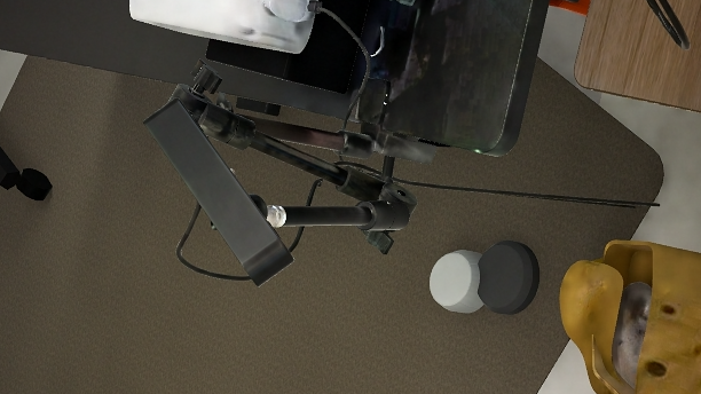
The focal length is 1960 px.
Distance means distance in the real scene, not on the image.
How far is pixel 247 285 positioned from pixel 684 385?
0.933 meters

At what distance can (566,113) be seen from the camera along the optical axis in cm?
247.5

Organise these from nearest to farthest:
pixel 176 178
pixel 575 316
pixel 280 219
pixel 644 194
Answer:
pixel 280 219, pixel 575 316, pixel 644 194, pixel 176 178

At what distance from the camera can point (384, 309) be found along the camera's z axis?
2.651m

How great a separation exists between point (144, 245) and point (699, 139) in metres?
1.021

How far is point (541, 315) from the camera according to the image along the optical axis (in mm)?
2459

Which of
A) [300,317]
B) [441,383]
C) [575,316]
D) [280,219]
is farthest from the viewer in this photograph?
[300,317]

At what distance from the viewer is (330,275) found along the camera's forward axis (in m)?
2.733

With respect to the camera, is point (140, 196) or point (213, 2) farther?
point (140, 196)

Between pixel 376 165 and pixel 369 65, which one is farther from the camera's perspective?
pixel 376 165

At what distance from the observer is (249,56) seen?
171.7 cm

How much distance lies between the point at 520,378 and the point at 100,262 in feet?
2.913

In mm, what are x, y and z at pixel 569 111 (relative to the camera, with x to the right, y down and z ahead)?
(276, -107, 2472)

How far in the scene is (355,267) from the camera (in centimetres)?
270.1

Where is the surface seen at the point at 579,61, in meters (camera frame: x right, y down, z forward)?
(0.181, -0.108, 1.558)

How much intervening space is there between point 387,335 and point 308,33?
1.057 m

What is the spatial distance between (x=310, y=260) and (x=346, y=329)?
125 mm

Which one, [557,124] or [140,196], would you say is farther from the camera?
[140,196]

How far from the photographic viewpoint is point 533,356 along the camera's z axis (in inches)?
96.80

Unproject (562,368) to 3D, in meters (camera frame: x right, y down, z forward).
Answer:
(0.262, 0.211, 2.427)

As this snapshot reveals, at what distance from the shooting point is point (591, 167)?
2435 mm

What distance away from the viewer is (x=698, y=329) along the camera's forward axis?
6.835 ft

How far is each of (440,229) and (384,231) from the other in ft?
3.264
